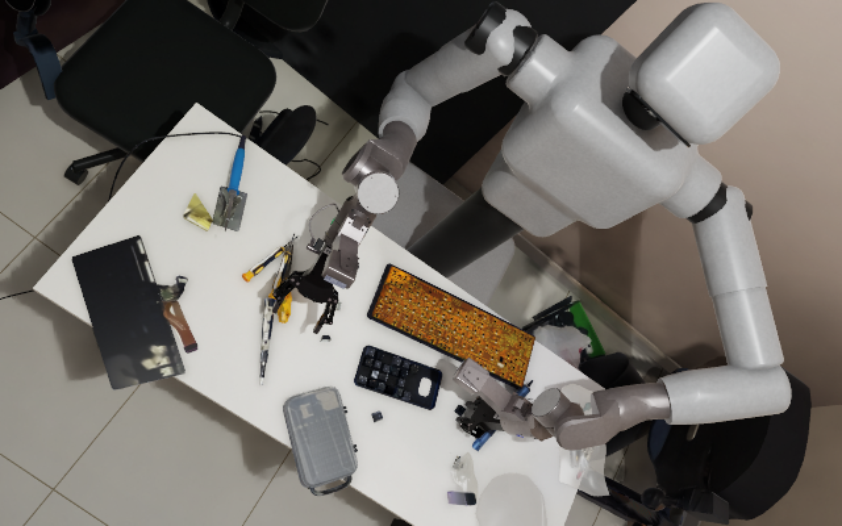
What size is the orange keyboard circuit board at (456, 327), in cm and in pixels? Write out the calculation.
Physical span ≈ 34.5 cm
Opposite edges: (381, 291), (528, 361)
Span in the image = √((528 − 381)² + (361 − 291)²) = 163 px
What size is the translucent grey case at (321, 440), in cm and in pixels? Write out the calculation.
Physical span ≈ 18.2 cm
Opposite edges: (310, 390), (334, 491)
Span in the image = √((334 − 310)² + (491 − 390)²) = 104 px
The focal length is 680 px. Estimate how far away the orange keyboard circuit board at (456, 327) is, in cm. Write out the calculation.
Depth = focal length × physical span / span in the image = 680 × 34.5 / 163 = 143.9 cm
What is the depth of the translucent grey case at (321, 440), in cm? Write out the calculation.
Depth = focal length × physical span / span in the image = 680 × 18.2 / 104 = 119.0 cm
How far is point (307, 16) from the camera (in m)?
1.581
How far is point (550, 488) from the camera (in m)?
1.379
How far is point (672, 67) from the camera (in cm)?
86.6
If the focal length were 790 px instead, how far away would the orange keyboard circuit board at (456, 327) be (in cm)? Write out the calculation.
Depth = focal length × physical span / span in the image = 790 × 34.5 / 163 = 167.2 cm
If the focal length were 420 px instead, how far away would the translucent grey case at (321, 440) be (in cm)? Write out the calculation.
Depth = focal length × physical span / span in the image = 420 × 18.2 / 104 = 73.5 cm
